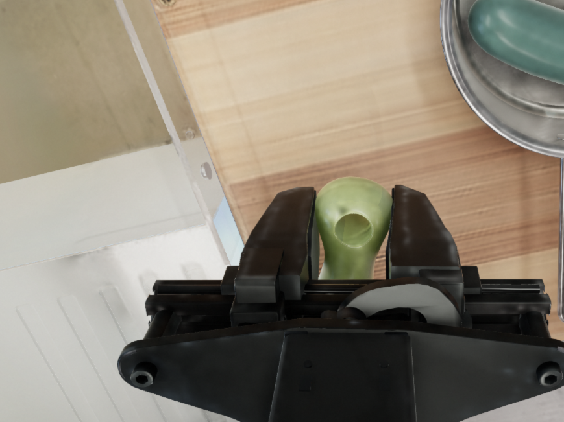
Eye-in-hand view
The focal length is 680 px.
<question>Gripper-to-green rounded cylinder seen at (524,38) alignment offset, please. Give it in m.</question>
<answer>0.05 meters right / 0.05 meters up</answer>
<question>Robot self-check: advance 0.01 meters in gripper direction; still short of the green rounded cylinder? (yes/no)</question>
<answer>yes</answer>
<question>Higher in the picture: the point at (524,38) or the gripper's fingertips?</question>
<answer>the point at (524,38)</answer>
